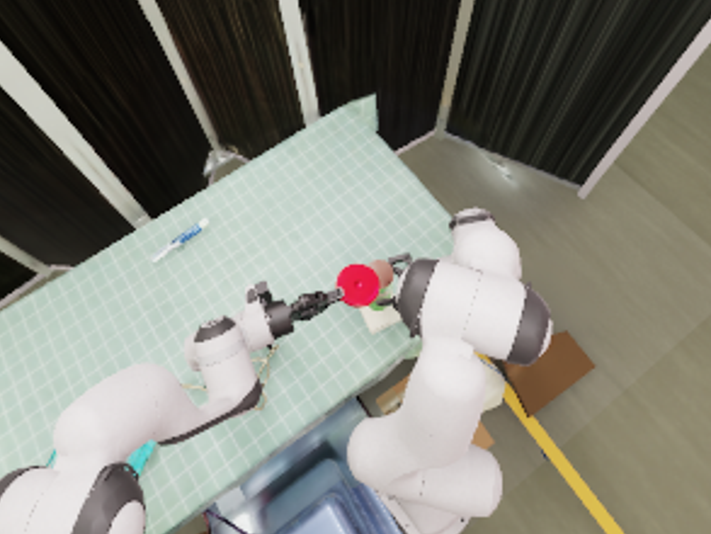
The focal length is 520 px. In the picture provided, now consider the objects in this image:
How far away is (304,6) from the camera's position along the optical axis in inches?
47.51

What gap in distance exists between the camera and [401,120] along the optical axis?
211.6 centimetres

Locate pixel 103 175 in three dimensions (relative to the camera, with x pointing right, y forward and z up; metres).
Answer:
(-0.747, 1.458, 0.268)

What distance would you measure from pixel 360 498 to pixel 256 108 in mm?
1281

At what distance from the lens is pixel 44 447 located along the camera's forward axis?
4.349 feet

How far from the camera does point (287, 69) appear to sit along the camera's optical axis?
1.474 metres

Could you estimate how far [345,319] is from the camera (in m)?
1.415

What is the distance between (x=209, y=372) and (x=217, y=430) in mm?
371

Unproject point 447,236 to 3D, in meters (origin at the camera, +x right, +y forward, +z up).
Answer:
(0.250, 1.482, 0.095)

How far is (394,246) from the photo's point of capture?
4.838 feet

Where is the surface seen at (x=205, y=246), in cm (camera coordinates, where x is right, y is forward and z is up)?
(-43.8, 148.1, 6.6)

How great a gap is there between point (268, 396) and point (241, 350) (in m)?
0.351

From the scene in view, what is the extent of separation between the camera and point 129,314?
4.668ft

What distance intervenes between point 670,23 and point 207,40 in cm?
137.3

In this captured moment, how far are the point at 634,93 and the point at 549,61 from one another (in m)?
0.285

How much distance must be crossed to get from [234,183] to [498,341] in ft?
3.409

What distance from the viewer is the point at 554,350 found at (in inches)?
82.56

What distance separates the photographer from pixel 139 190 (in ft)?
5.457
